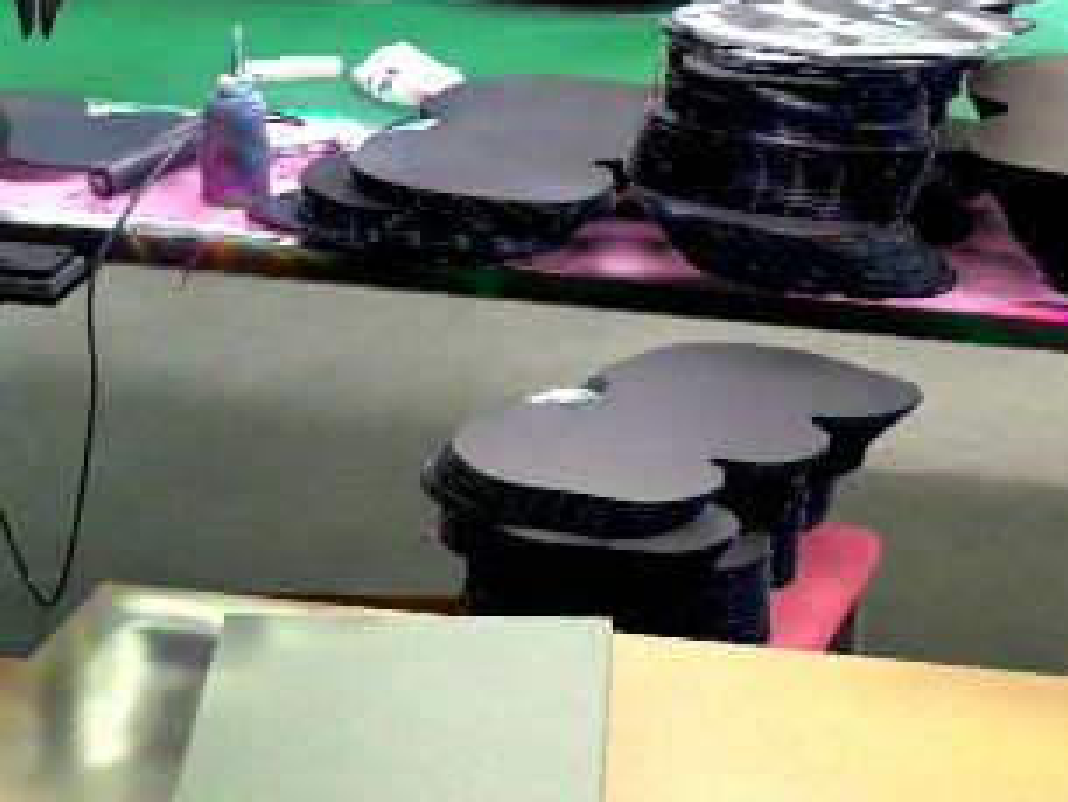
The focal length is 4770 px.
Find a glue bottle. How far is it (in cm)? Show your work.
Pixel: (222, 152)
Opposite edges: (234, 98), (234, 210)
Apparent span = 210 − 98 = 112 px
True span ≈ 10.4 cm
Distance = focal length × true span / apparent span = 4770 × 10.4 / 112 = 442.9 cm
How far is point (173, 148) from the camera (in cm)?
441.5
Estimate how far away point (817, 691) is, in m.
3.495
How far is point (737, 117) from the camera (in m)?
4.230
